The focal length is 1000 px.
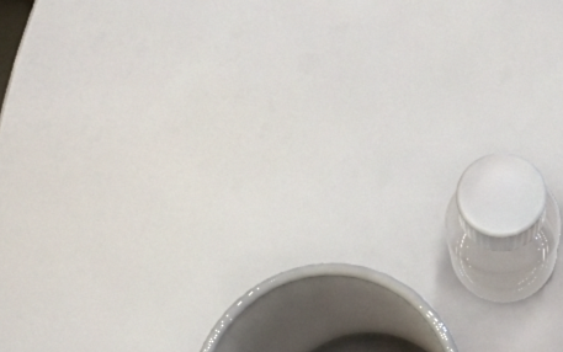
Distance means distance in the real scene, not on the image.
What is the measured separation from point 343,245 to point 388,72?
0.256 ft

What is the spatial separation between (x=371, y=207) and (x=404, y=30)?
81 millimetres

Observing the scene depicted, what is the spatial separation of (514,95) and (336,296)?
136mm

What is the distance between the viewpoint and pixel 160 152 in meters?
0.431

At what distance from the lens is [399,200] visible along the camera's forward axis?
15.74 inches

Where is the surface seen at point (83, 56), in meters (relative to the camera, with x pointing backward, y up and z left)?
(-0.456, 0.053, 0.088)

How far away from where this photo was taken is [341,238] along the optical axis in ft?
1.311

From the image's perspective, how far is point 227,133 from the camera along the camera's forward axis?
0.427m

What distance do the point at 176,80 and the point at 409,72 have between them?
0.102 meters

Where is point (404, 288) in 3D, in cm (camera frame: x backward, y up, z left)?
(-28.8, -3.3, -3.6)

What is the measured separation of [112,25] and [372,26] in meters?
0.118

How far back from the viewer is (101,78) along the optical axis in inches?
17.72

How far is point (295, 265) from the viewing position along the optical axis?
0.400 m

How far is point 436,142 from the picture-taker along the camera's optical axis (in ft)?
1.329

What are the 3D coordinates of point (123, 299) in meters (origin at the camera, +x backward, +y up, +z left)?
(-0.411, -0.051, 0.064)

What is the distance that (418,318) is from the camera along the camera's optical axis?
298mm

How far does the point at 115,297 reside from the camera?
0.412 meters

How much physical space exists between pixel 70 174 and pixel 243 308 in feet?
0.541
